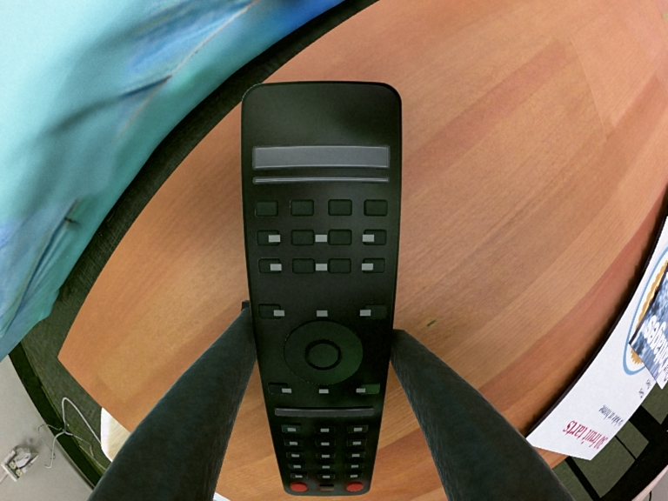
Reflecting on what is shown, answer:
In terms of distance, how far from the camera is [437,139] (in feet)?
0.411

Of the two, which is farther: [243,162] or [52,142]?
[52,142]

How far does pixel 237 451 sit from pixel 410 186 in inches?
8.66

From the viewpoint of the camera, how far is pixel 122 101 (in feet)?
0.895

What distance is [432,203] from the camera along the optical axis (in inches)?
5.23

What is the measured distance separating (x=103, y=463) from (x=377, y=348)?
1.843m

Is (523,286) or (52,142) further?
(52,142)

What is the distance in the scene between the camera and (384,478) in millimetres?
188

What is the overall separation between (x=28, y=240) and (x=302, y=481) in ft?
1.672

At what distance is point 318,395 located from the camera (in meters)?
0.090

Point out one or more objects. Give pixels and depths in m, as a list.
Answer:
- black remote control [323,311]: 0.080 m
- magazine [615,402]: 0.167 m
- couch [34,295]: 0.395 m

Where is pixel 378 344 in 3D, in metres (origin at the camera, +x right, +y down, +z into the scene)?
(0.014, 0.029, 0.085)

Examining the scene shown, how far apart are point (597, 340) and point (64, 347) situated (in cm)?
43.4

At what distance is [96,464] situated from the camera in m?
0.918

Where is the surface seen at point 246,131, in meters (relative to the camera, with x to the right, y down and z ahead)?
(-0.023, -0.031, 0.069)

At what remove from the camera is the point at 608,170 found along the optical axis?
0.126 metres

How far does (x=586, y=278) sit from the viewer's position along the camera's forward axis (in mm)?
144

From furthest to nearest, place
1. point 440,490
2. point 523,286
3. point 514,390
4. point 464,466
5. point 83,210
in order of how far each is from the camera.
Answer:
point 83,210 → point 440,490 → point 514,390 → point 523,286 → point 464,466
